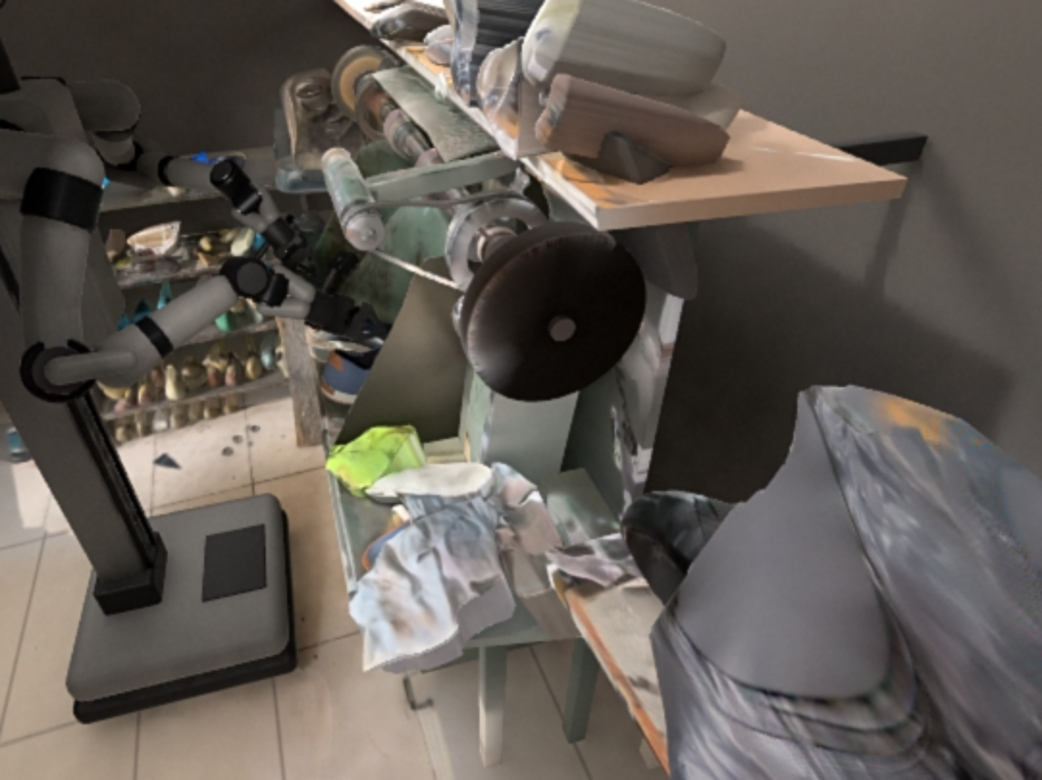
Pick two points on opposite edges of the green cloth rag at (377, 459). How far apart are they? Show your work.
Physical size ≈ 14.8 cm
Endpoints: (337, 479), (419, 440)
Size in pixels = √((419 - 337)² + (479 - 440)²) = 91 px
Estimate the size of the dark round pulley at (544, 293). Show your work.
Physical size ≈ 18.6 cm
Endpoints: (460, 310), (643, 274)
Size in pixels = √((643 - 460)² + (310 - 274)²) = 187 px
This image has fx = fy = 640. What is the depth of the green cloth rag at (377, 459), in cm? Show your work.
Depth = focal length · physical size / size in pixels = 640 · 14.8 / 91 = 104.1 cm
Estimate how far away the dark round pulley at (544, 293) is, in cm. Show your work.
Depth = focal length · physical size / size in pixels = 640 · 18.6 / 187 = 63.7 cm
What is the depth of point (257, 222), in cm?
126.4
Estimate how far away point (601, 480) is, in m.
1.024
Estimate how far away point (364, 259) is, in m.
1.535
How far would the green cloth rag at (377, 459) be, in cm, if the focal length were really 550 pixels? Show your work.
Depth = focal length · physical size / size in pixels = 550 · 14.8 / 91 = 89.5 cm
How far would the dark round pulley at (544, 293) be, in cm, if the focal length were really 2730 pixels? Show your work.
Depth = focal length · physical size / size in pixels = 2730 · 18.6 / 187 = 271.5 cm
